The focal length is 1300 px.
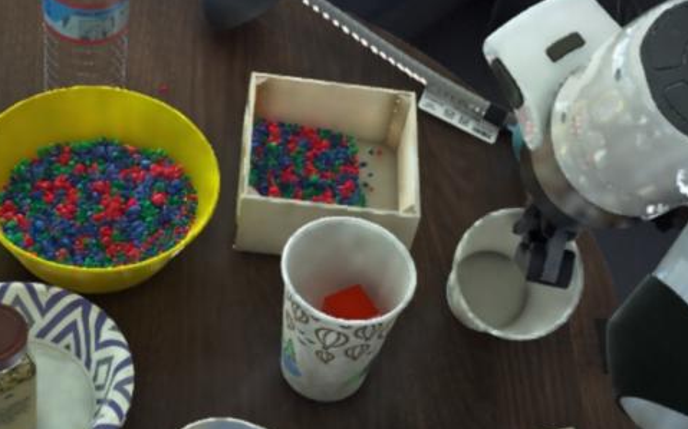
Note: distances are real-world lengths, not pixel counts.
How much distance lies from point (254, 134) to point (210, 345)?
0.198 m

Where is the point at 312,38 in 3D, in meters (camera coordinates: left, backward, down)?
(0.028, -1.154, -0.156)

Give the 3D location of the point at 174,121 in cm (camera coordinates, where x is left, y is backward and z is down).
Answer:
(12.7, -97.7, -7.0)

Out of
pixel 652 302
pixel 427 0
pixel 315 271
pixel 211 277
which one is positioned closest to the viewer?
pixel 652 302

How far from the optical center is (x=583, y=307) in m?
1.006

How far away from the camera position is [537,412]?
0.936m

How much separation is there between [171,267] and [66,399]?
137mm

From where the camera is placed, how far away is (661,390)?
0.566 m

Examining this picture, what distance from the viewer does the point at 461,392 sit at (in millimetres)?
936

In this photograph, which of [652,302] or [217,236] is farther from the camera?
[217,236]

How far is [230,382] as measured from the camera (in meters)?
0.910

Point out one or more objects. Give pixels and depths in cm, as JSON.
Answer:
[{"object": "wooden box", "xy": [395, 109], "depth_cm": 104.7}, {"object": "paper cup", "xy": [322, 263], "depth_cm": 89.7}, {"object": "yellow bowl", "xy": [125, 177], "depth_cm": 98.8}]

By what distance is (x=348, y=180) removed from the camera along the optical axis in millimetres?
1041

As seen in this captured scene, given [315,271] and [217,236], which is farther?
[217,236]

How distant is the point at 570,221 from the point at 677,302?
17.6cm

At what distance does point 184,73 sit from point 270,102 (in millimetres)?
97

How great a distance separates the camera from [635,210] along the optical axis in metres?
0.652

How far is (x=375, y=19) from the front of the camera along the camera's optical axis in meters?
1.930
